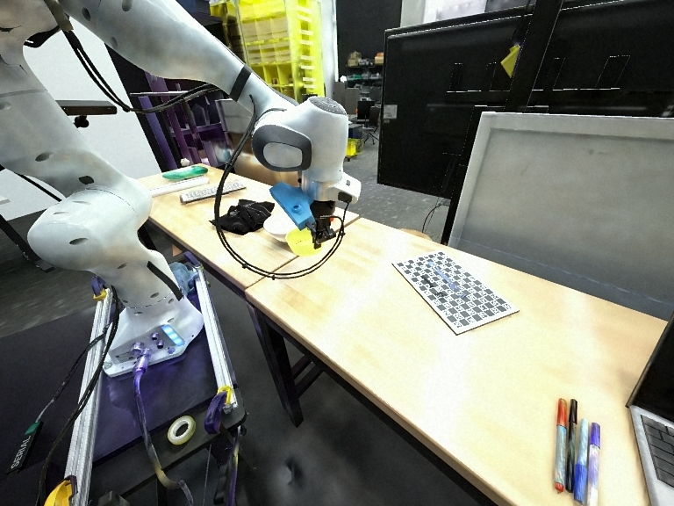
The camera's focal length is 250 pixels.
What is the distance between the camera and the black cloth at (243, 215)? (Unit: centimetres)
101.9 cm.

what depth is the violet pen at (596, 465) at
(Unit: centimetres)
38.2 cm.

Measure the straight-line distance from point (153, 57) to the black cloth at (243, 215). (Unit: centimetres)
69.6 cm.

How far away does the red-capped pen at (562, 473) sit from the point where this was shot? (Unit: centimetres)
37.4 cm.

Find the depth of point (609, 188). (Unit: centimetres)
67.1 cm.

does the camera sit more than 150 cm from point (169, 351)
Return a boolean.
False

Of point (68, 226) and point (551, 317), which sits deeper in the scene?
Point (551, 317).

